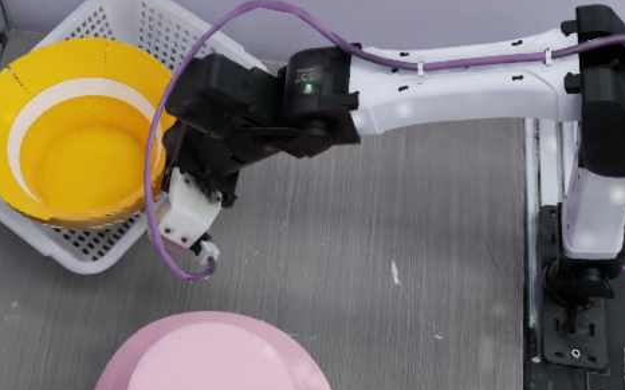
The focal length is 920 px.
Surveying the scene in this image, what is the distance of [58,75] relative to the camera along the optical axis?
3.538ft

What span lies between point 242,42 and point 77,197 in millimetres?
341

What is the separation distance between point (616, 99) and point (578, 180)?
172mm

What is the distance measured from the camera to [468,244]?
3.801 ft

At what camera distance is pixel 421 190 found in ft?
3.89

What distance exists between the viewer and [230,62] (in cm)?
80.5

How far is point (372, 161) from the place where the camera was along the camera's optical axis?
1.20 metres

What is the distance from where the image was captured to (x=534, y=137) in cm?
124.8

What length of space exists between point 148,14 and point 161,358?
1.838ft

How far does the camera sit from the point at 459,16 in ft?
3.97

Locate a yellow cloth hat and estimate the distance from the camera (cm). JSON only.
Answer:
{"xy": [44, 138], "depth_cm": 111.6}

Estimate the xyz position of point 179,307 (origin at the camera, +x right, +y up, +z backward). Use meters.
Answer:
(-0.158, -0.133, -1.082)

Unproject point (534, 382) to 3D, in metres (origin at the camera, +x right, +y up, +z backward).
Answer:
(0.247, -0.211, -1.087)

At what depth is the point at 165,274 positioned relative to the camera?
1.10 metres

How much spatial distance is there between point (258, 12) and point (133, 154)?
26.1 centimetres
